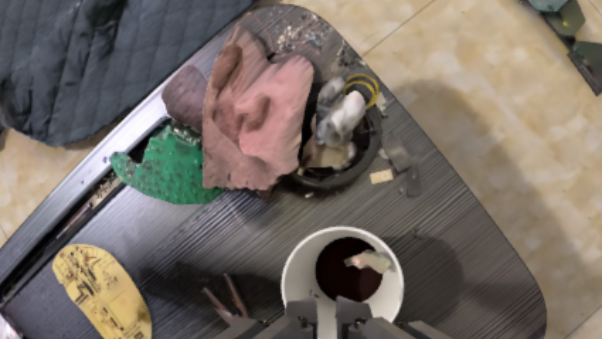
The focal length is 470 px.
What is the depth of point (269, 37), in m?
0.394
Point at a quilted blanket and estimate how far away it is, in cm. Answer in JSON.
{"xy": [87, 43], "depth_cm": 67.2}
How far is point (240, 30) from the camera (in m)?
0.382
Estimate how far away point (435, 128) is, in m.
0.620
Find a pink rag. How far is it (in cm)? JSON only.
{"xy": [259, 141], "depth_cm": 35.3}
